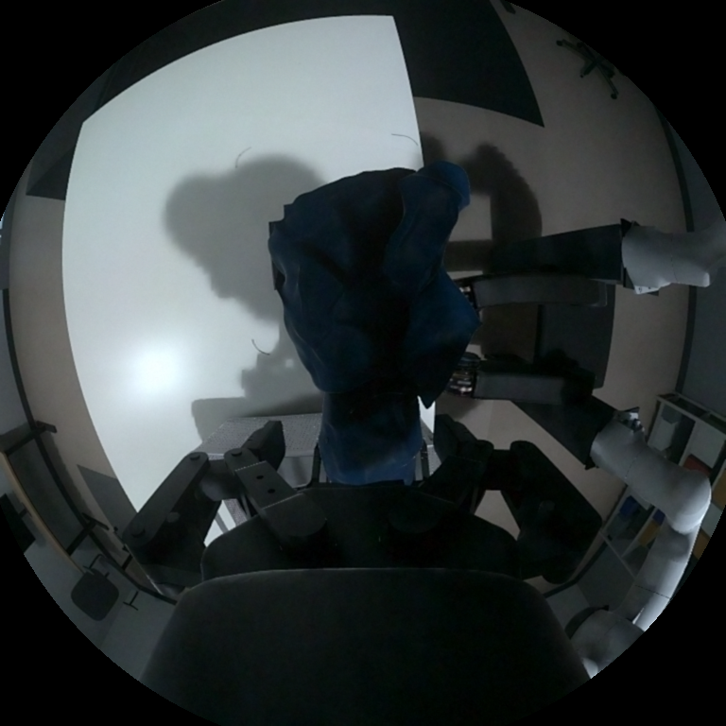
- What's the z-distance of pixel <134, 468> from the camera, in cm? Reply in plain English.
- Looking through the camera, pixel <134, 468> is about 45.4 centimetres away.
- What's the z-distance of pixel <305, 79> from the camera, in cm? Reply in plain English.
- Looking through the camera, pixel <305, 79> is about 25.8 centimetres away.
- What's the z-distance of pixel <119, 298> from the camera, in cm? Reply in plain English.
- Looking through the camera, pixel <119, 298> is about 34.8 centimetres away.
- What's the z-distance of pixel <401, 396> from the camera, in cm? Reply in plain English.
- Looking through the camera, pixel <401, 396> is about 16.0 centimetres away.
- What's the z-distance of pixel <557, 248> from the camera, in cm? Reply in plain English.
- Looking through the camera, pixel <557, 248> is about 62.0 centimetres away.
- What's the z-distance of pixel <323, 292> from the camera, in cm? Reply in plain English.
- Looking through the camera, pixel <323, 292> is about 12.1 centimetres away.
